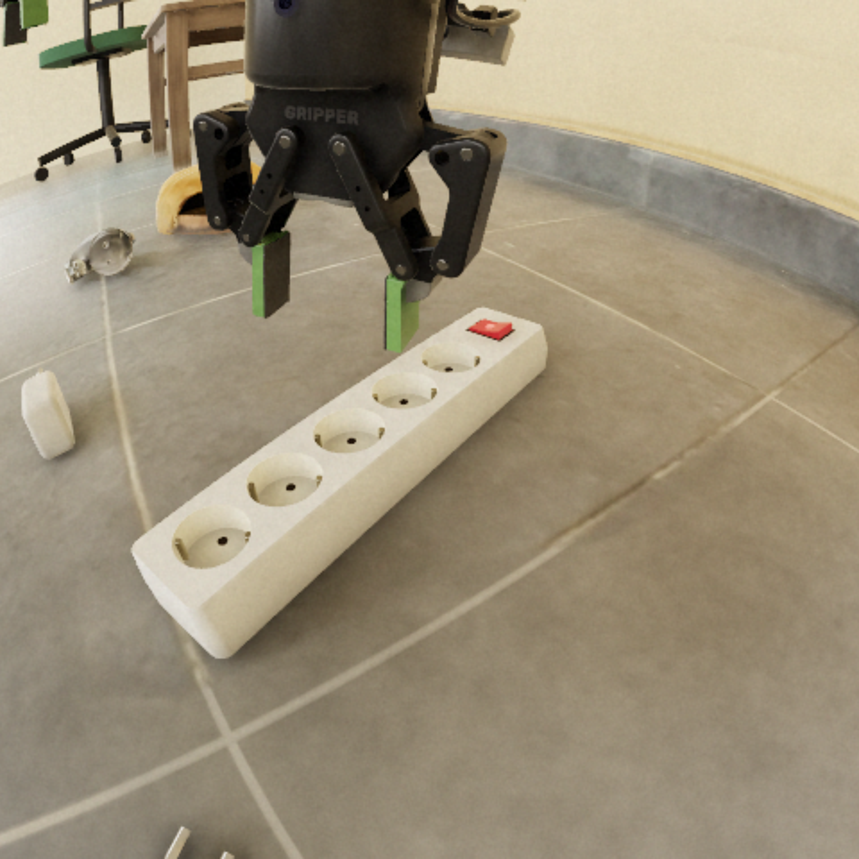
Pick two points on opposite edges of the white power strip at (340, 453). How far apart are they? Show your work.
Physical size ≈ 6.3 cm
Edges: (306, 417), (390, 507)
Size in pixels = √((390 - 306)² + (507 - 417)²) = 123 px
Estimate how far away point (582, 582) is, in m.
0.240
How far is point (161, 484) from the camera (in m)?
0.265
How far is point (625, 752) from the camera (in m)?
0.175
